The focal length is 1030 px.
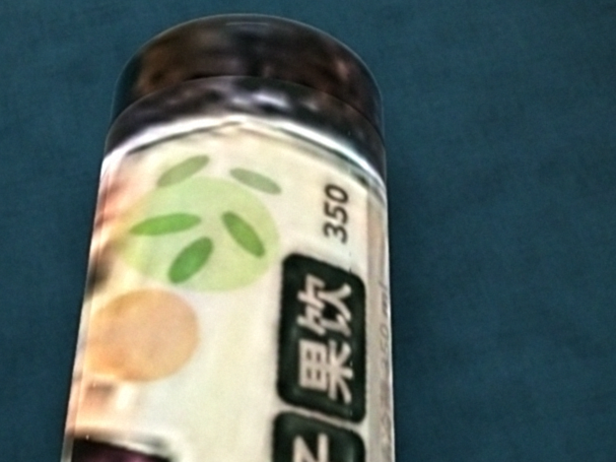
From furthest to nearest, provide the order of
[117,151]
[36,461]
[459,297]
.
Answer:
[459,297]
[36,461]
[117,151]

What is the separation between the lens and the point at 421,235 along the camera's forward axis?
0.273 m

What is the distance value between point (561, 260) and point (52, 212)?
0.134 m

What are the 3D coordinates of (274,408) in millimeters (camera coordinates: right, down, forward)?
(-6, 31, 181)

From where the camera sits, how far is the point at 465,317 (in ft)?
0.857

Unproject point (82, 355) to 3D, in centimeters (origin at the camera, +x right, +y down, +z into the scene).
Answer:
(-4.4, 2.5, 20.2)

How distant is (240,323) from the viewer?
0.187m

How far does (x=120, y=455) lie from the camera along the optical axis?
179 mm

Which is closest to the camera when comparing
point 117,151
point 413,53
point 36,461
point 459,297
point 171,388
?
point 171,388

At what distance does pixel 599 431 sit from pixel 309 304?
0.092 meters

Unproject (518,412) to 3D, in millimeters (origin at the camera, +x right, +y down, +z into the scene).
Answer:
(50, 43, 249)

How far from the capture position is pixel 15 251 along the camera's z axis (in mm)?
271

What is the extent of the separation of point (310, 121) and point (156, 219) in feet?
0.127

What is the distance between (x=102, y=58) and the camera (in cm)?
30.4

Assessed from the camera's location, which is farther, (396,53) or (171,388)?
(396,53)

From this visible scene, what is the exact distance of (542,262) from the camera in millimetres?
269

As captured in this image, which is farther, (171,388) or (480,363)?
(480,363)

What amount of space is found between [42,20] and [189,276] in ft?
0.497

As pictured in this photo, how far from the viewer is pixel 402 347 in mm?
257

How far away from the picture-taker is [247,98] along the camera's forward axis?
21.3 centimetres

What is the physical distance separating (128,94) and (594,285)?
4.96 inches

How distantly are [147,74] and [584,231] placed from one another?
0.122 meters

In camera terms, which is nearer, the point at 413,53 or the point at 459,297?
the point at 459,297
